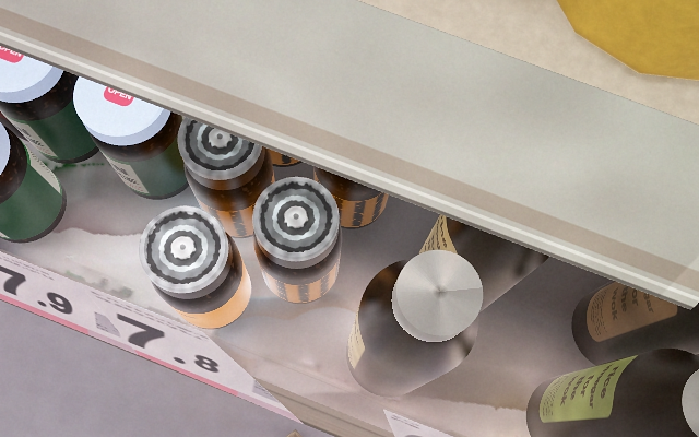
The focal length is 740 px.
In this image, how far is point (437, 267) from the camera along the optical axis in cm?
25.6

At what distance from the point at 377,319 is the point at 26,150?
0.739ft

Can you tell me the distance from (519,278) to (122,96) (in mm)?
211

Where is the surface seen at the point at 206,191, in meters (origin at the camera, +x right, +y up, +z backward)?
(-0.072, 0.014, -0.376)

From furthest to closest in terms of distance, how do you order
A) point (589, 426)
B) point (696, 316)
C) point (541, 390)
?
1. point (541, 390)
2. point (589, 426)
3. point (696, 316)

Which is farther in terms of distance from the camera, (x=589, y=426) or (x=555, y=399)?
(x=555, y=399)

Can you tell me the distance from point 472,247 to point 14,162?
0.236 m

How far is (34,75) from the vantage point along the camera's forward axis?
0.368 meters

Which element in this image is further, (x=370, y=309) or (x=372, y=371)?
(x=372, y=371)

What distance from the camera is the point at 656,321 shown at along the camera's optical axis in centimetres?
33.7

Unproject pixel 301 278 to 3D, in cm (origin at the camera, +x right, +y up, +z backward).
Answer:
(-2.4, -3.0, -37.2)

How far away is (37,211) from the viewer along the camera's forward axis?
0.416 m

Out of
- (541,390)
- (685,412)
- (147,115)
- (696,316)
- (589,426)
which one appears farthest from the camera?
(541,390)

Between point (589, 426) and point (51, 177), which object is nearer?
point (589, 426)

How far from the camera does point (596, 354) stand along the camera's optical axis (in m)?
0.419

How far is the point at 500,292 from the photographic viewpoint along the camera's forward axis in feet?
1.162

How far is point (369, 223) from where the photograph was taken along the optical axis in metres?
0.451

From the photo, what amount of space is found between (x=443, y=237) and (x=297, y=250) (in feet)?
0.223

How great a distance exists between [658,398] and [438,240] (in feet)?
0.373

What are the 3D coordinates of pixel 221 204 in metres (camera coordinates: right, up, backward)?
(-0.067, 0.007, -0.385)

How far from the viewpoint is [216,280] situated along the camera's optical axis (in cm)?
34.4

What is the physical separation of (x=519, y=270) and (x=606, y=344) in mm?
121

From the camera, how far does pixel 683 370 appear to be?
10.89 inches
